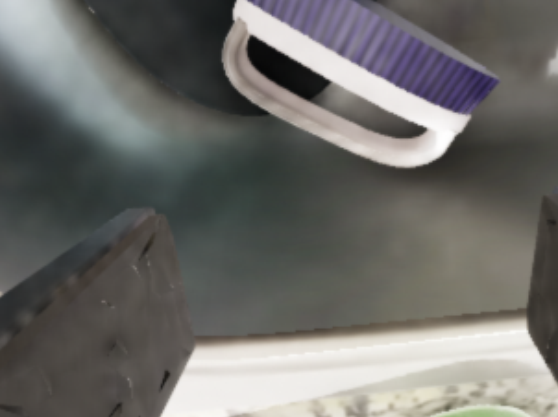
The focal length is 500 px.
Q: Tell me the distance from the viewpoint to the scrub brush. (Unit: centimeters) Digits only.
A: 21.2
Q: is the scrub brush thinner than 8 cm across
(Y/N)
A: Y
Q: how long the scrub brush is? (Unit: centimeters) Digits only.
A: 11.8
